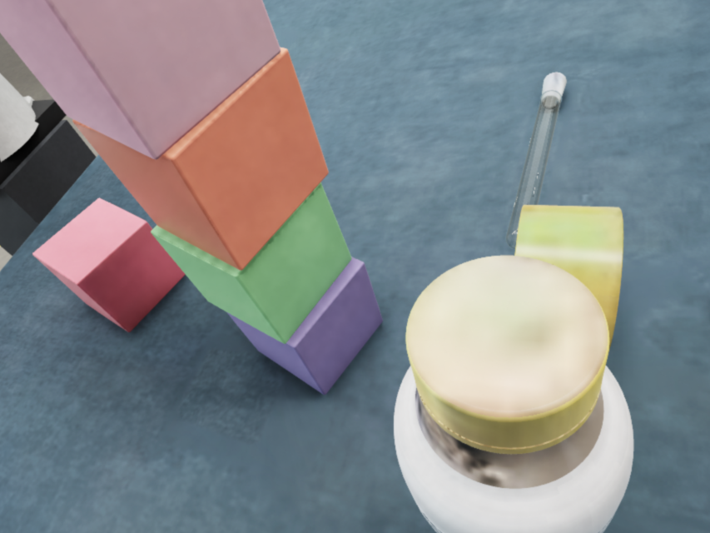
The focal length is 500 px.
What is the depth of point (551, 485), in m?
0.111
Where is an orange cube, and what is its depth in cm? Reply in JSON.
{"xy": [240, 154], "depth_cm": 20.6}
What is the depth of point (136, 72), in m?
0.162
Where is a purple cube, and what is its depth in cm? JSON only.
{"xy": [355, 301], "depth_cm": 32.0}
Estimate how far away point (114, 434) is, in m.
0.362
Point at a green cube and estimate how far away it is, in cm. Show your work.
Pixel: (317, 251)
Edges: (199, 290), (348, 251)
Apparent size = √((348 − 199)² + (290 − 251)²) = 154 px
Actual size ≈ 9.3 cm
Depth = focal length × actual size ÷ apparent size = 500 × 9.3 ÷ 154 = 30.2 cm
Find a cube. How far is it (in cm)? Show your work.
Pixel: (103, 241)
Edges: (71, 220), (158, 303)
Apparent size = √((158 − 71)² + (303 − 220)²) = 120 px
Actual size ≈ 9.6 cm
Depth = focal length × actual size ÷ apparent size = 500 × 9.6 ÷ 120 = 40.0 cm
